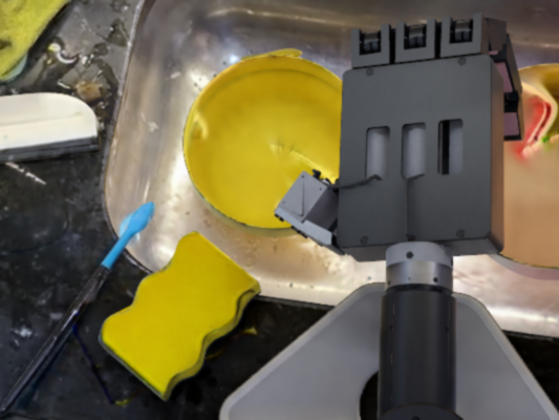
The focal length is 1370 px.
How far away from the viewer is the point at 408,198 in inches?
35.77

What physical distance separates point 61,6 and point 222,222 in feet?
0.789

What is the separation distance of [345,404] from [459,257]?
254 mm

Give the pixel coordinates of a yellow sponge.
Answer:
[170, 344]

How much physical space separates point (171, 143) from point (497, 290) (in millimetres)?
314

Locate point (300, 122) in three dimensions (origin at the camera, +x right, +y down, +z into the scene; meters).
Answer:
(0.019, -0.079, 1.232)

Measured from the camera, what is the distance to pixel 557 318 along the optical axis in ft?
3.793

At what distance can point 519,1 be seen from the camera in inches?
44.88

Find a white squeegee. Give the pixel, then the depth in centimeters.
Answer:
(44, 128), 105.7 centimeters

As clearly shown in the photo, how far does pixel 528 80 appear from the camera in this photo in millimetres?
1164

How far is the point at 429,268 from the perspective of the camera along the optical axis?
2.936 feet

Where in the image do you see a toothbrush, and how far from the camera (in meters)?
(97, 279), 1.018 meters

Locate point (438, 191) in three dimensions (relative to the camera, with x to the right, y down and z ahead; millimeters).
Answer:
(106, -12, 909)

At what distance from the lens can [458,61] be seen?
3.062ft

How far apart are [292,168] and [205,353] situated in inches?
10.74

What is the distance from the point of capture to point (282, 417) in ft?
3.200

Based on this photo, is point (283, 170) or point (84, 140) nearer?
point (84, 140)

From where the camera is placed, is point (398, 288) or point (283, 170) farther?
point (283, 170)

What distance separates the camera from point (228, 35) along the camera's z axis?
124.2 cm

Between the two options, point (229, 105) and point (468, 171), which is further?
point (229, 105)
